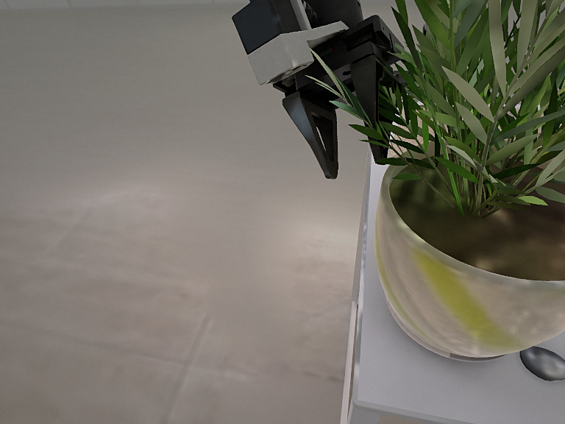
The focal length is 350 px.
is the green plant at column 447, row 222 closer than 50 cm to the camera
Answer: Yep
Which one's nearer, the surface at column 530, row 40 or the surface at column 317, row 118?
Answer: surface at column 530, row 40
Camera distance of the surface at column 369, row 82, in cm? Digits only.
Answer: 25.5
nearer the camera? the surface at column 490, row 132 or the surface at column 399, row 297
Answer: surface at column 490, row 132
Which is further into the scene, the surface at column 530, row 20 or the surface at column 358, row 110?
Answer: surface at column 358, row 110
